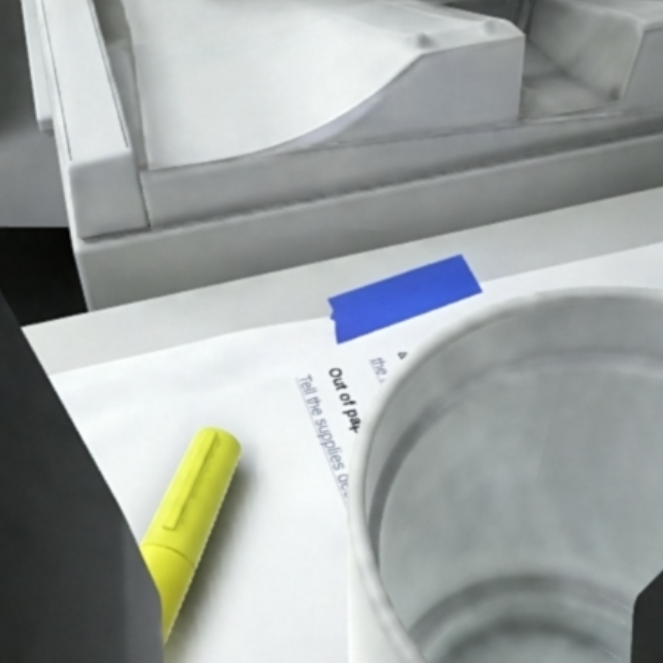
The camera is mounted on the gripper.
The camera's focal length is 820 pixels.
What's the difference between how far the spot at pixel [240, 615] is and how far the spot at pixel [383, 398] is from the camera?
97 millimeters
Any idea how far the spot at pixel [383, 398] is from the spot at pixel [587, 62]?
300 millimeters
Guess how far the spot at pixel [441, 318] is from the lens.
306 millimeters
